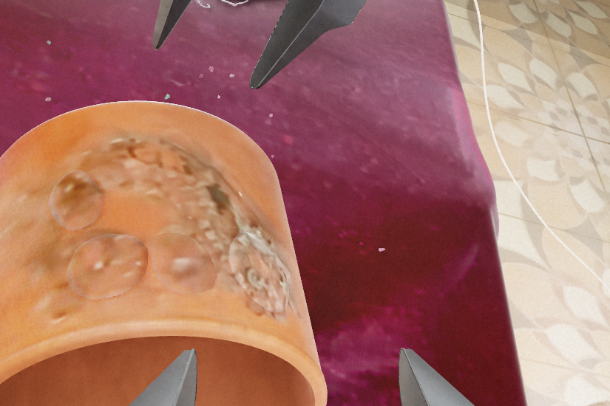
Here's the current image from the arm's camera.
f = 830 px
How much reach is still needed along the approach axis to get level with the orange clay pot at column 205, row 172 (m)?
0.150 m
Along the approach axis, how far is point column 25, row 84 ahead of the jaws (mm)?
323 mm
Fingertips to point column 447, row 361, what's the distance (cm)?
30.3 cm
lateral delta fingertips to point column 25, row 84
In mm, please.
left 138 mm
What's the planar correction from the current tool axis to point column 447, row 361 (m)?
right 0.079 m, then down 0.149 m
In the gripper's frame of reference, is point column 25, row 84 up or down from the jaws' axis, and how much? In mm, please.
down 25 mm
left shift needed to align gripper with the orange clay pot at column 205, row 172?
yes
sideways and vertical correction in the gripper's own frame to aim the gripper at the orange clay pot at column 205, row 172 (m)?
left 0.028 m, then down 0.018 m
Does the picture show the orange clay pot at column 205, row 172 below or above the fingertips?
above
